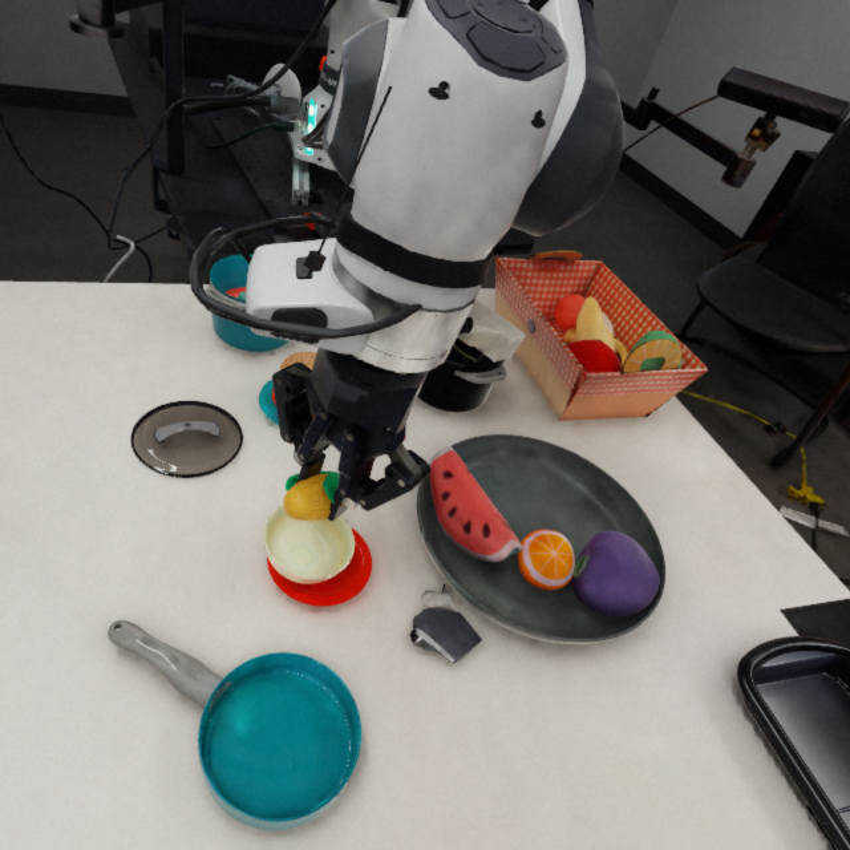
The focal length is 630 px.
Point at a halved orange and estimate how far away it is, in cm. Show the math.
Location: (549, 570)
Edge pixels: (546, 530), (546, 589)
Apparent size = 589 - 530 = 59 px
Real size: about 5.5 cm
Depth = focal length * real size / apparent size = 630 * 5.5 / 59 = 58.7 cm
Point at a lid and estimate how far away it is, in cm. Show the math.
Location: (173, 426)
Edge pixels: (130, 439), (243, 439)
Apparent size = 243 - 130 = 113 px
Real size: about 11.3 cm
Depth = focal length * real size / apparent size = 630 * 11.3 / 113 = 63.0 cm
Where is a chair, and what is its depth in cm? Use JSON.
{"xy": [776, 306], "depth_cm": 193.1}
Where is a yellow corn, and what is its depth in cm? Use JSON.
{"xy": [298, 502], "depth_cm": 47.6}
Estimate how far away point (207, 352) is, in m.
0.775
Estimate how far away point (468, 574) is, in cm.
59.4
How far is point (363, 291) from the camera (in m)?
0.335
